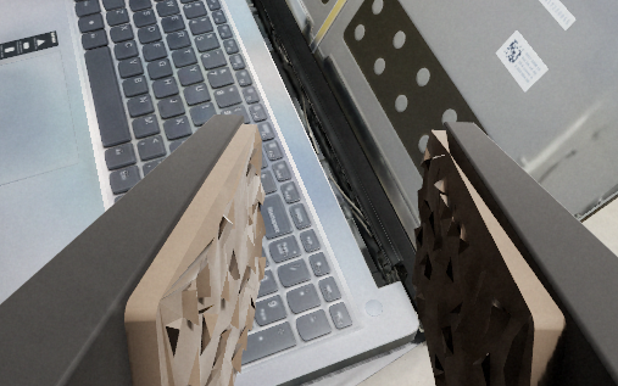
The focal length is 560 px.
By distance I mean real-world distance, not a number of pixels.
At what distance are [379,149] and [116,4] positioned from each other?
0.244 metres

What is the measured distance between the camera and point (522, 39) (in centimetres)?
24.8

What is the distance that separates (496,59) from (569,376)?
0.814 ft

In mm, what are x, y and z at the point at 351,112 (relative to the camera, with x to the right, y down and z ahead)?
(26, -49, 344)

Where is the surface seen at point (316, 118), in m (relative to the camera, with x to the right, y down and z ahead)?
(0.005, -0.049, 0.371)

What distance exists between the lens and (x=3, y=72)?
1.293 ft

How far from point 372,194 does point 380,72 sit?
7.1cm

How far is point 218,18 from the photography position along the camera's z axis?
41.7cm

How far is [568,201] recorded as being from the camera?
228mm

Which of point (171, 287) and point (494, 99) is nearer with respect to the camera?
point (171, 287)

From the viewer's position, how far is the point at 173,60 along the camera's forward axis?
15.55 inches

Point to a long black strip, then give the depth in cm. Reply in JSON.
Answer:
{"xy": [400, 245], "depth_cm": 29.9}

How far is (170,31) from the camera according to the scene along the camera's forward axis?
41.2 centimetres

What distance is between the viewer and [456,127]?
7.3cm

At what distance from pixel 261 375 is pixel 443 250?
232 mm

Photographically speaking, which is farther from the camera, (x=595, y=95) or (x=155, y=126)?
(x=155, y=126)

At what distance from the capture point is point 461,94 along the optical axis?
27.5 cm

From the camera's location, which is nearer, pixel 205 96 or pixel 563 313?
pixel 563 313
